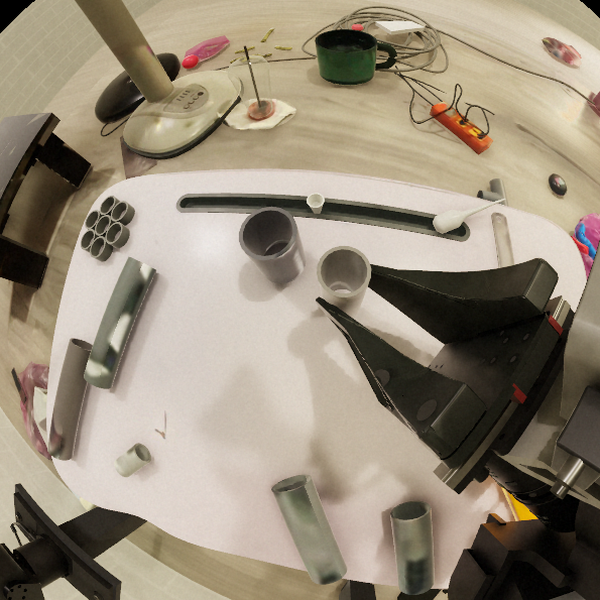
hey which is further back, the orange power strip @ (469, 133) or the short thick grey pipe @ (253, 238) orange power strip
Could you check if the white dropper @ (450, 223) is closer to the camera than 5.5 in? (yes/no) no
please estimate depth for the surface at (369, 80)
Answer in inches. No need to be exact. 24
